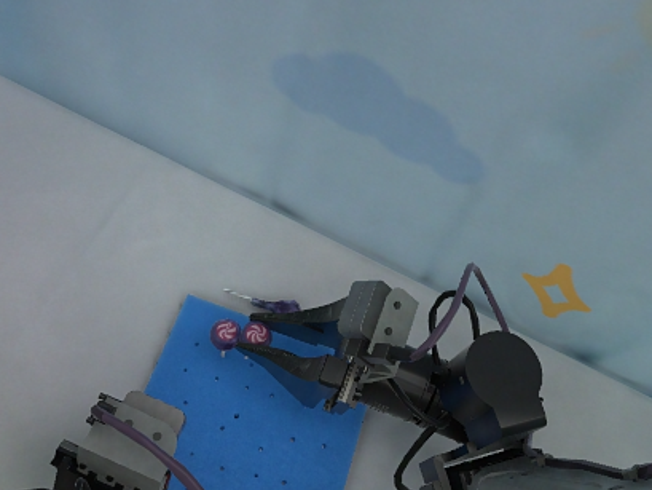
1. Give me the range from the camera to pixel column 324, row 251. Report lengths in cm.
76.9 centimeters
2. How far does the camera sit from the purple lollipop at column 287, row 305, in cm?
70.9 centimeters
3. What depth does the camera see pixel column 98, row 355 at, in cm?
68.0 centimeters
